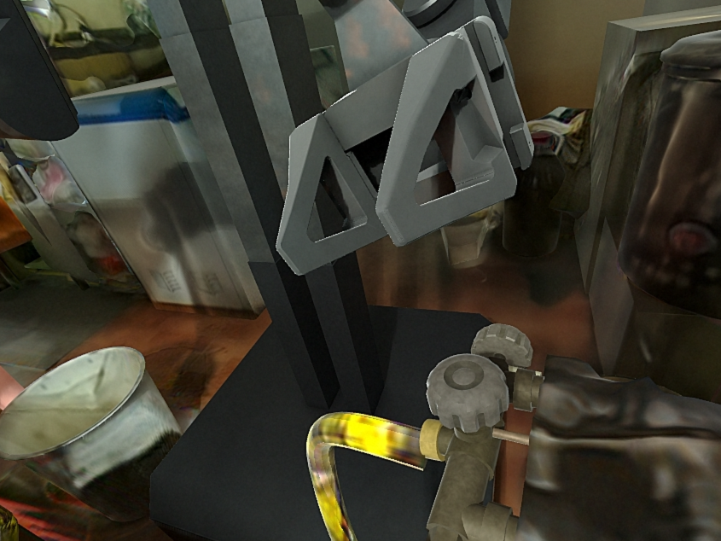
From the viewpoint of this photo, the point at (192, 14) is 42.5 cm away.
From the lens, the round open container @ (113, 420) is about 77.7 cm away.
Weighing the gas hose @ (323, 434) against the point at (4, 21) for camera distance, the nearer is the gas hose @ (323, 434).
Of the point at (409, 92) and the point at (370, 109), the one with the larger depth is the point at (370, 109).
